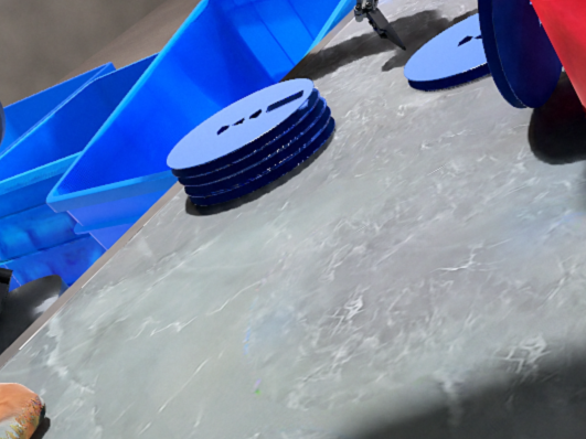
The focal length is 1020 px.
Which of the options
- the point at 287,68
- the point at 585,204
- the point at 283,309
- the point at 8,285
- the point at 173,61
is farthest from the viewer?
the point at 287,68

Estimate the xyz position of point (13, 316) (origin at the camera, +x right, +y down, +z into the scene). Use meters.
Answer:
(-0.364, 0.126, 1.331)

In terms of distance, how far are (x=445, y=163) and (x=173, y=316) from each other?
25.9 cm

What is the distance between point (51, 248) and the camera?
6.534 feet

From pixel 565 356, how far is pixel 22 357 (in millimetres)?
559

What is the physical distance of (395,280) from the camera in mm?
711

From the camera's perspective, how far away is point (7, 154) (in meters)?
2.183

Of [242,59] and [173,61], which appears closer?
[173,61]

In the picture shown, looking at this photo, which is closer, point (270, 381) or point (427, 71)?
point (270, 381)

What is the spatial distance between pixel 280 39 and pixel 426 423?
146.1 centimetres

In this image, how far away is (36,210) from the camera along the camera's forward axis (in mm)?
1964

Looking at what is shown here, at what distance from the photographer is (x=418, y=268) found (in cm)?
71.0

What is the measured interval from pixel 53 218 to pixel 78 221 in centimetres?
32.2

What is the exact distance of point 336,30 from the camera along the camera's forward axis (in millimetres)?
1443

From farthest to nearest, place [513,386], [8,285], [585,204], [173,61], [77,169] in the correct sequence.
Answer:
[173,61], [77,169], [8,285], [585,204], [513,386]

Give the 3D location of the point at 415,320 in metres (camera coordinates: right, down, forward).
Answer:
(0.078, 0.065, 0.652)

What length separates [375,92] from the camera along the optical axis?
43.57 inches

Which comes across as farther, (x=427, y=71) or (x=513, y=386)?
(x=427, y=71)

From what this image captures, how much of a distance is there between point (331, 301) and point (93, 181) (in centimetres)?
104.9

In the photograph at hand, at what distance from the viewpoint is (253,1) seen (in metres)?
1.900

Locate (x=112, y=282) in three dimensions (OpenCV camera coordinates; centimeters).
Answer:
(-17.6, 6.2, 99.3)

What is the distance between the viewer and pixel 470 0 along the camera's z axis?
4.058 feet

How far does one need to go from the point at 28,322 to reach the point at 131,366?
521 millimetres
